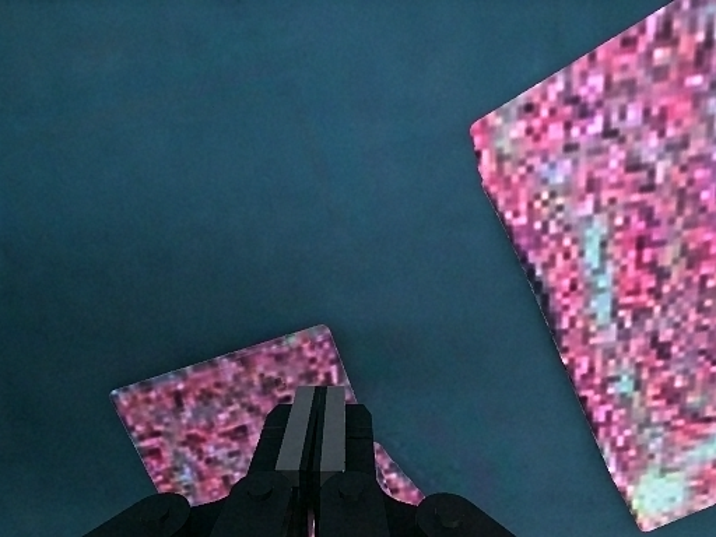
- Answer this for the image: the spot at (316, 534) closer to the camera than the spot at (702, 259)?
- yes
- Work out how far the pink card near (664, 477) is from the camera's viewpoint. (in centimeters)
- approx. 18.1 cm
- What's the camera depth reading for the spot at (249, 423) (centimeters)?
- approx. 17.5 cm
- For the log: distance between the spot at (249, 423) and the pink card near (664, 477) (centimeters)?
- approx. 16.1 cm
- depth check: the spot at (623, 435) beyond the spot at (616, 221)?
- yes
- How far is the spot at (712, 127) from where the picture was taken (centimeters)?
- approx. 14.5 cm
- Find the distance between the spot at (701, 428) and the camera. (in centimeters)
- approx. 17.5 cm
